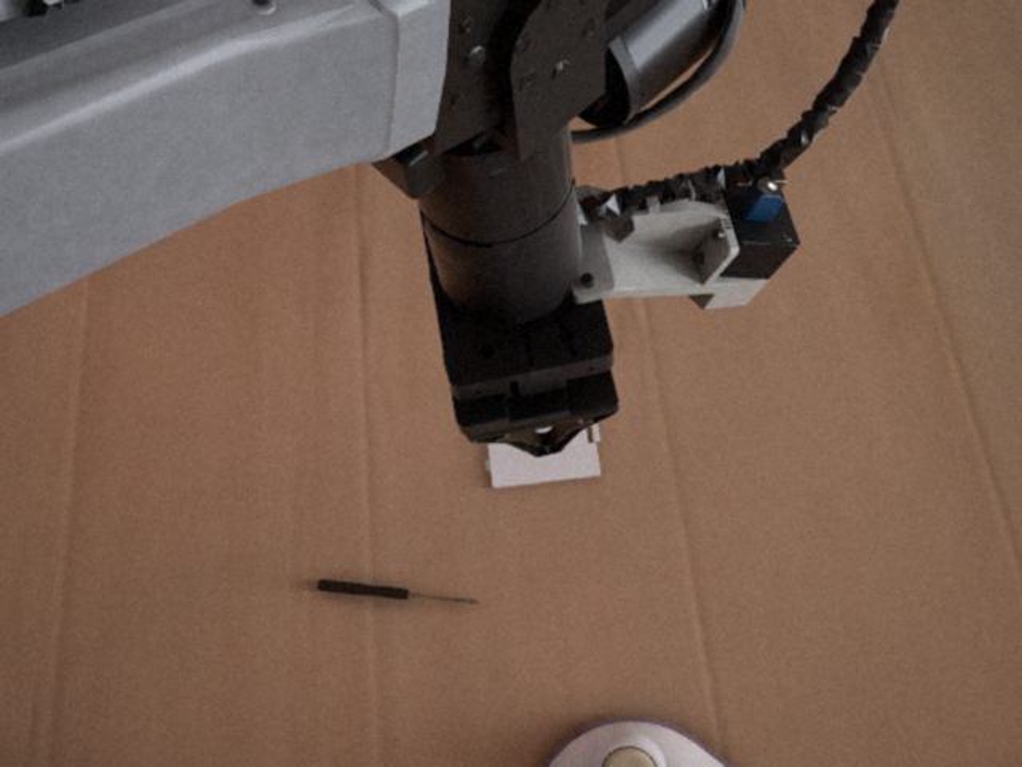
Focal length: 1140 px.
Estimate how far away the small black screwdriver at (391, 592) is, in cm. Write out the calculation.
Physical size ≈ 8.6 cm
Opposite edges: (317, 584), (479, 602)
Size in pixels = √((479 − 317)² + (602 − 584)²) = 163 px
Distance = focal length × physical size ÷ size in pixels = 1140 × 8.6 ÷ 163 = 60.1 cm
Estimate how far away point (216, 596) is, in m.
0.615
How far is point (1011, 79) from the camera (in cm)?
74.1
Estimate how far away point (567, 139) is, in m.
0.376
